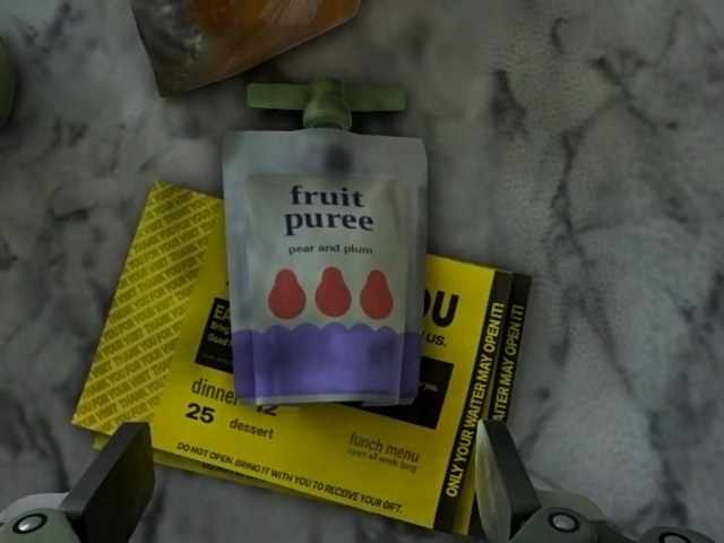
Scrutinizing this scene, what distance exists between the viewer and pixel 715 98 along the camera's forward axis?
260 millimetres

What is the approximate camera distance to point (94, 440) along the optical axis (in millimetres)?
232

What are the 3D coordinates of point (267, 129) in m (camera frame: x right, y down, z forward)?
(-0.040, -0.061, 0.256)

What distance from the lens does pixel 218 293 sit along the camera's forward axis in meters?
0.239

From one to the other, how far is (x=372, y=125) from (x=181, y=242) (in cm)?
9.4

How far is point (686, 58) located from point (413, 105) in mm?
123

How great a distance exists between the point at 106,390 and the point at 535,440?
16.7cm

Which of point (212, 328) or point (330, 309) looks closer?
point (330, 309)

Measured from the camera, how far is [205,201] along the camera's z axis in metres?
0.246

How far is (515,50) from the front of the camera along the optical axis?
0.263 meters

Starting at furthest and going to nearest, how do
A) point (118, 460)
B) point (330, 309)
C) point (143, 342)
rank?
1. point (143, 342)
2. point (330, 309)
3. point (118, 460)

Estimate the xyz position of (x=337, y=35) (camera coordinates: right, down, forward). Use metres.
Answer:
(-0.011, -0.104, 0.264)

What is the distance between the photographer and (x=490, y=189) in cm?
25.2

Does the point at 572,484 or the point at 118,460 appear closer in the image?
the point at 118,460

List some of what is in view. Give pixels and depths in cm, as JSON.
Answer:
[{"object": "white purple pouch", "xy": [294, 279], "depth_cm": 21.9}]

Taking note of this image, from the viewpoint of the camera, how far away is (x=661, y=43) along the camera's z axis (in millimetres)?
264

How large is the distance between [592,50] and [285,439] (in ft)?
0.691

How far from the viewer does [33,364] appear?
0.237 meters
